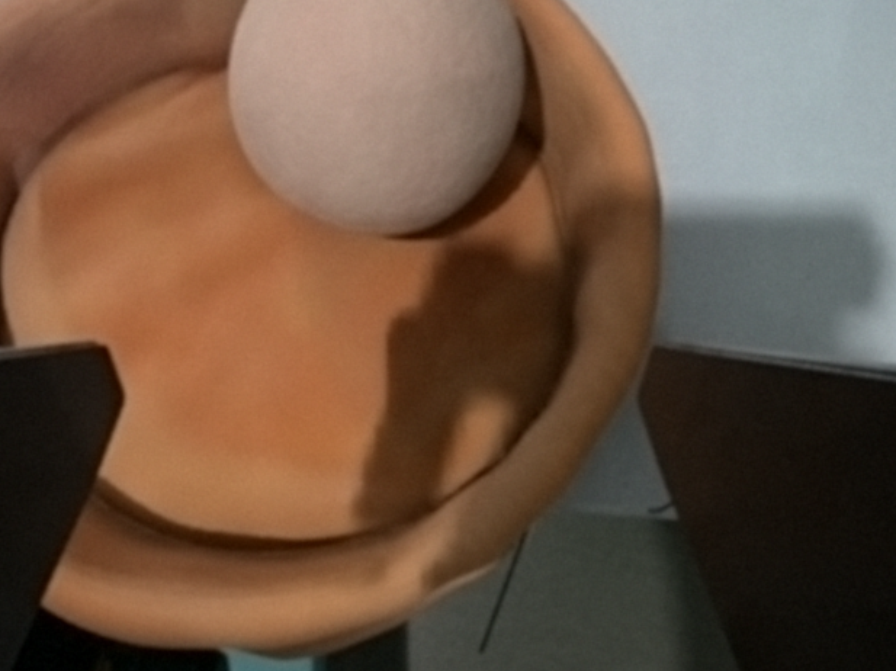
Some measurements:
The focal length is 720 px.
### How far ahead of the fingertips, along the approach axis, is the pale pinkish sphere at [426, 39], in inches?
3.8 inches.

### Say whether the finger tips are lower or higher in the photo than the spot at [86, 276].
Lower.

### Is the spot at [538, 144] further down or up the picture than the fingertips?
Up.

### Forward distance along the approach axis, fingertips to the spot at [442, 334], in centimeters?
9.6 centimeters.

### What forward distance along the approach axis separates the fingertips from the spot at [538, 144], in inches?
6.2 inches.

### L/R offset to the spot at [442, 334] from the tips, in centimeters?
1.7 centimeters to the right.

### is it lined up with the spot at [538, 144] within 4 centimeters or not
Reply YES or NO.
NO.

